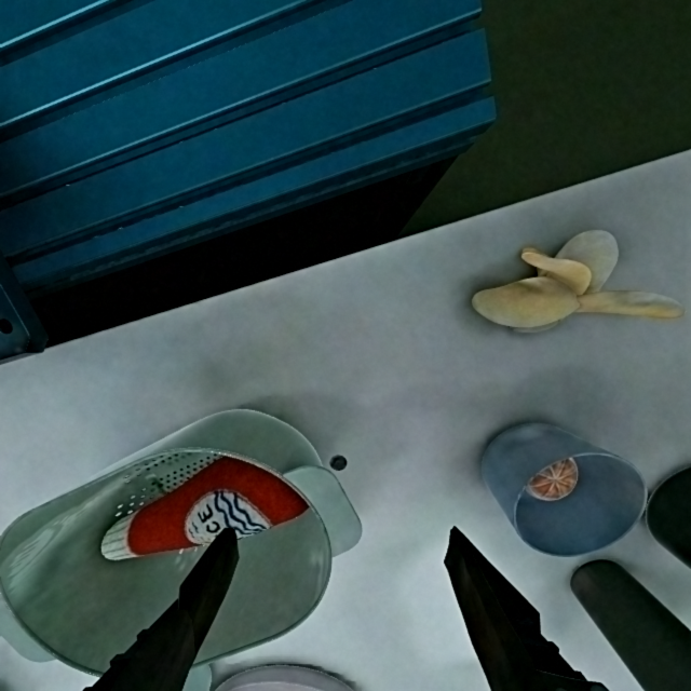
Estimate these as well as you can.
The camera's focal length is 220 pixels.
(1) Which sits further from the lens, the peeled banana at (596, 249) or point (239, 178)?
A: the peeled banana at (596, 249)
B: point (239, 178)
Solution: B: point (239, 178)
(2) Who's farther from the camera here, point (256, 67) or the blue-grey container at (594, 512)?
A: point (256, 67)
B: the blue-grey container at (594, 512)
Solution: B: the blue-grey container at (594, 512)
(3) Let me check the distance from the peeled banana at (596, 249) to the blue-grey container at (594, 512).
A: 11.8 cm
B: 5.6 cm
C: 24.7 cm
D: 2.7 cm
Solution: C: 24.7 cm
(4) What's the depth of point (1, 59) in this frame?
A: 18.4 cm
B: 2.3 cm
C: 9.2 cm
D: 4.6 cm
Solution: A: 18.4 cm
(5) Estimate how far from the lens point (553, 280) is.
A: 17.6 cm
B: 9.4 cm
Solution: A: 17.6 cm
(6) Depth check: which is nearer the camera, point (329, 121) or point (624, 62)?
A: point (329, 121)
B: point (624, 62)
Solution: A: point (329, 121)
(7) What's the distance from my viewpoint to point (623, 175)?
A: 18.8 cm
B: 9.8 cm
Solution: A: 18.8 cm
